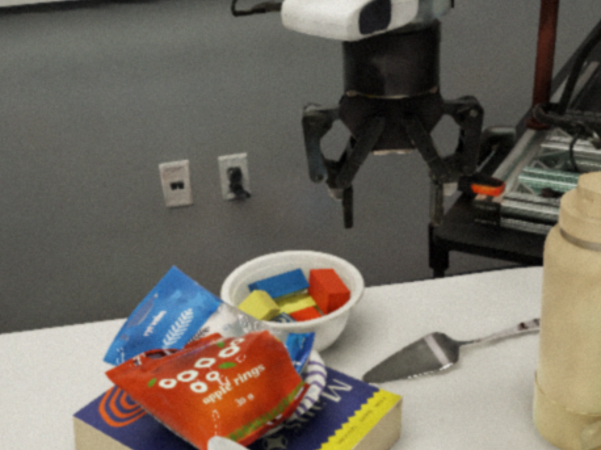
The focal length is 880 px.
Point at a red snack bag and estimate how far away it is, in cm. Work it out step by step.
Location: (240, 402)
Endpoints: (159, 421), (277, 338)
Apparent size = √((277 - 159)² + (421 - 338)²) = 144 px
Actual size ≈ 12.0 cm
Distance from the camera = focal length · actual size / apparent size = 880 · 12.0 / 144 = 73.3 cm
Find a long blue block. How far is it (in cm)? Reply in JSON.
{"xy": [284, 284], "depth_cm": 99.0}
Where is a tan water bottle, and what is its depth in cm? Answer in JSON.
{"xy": [584, 280], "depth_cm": 72.0}
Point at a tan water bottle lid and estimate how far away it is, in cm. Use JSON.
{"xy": [600, 222], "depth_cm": 70.5}
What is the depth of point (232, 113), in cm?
209.7
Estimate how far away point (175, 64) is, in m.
2.025
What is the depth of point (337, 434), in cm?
77.4
